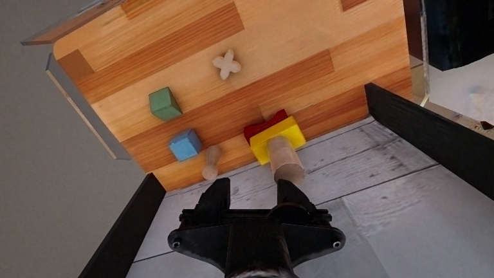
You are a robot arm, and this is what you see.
the wooden cylinder at x=283, y=162 left-right relation to gripper ... Right
the wooden cylinder at x=283, y=162 vertical alignment error from the tool axis, hand camera ... Up by 2 cm
fingers to the red arch block at x=253, y=131 forward along the tool axis ... 10 cm
wrist-cam vertical offset from the gripper's centerline to the spot at pixel x=314, y=83 ... Up by 9 cm
finger alignment to the yellow block at x=260, y=148 ... Right by 1 cm; up by 2 cm
the green triangular block at x=168, y=106 left-right offset relative to the gripper ... Left by 10 cm
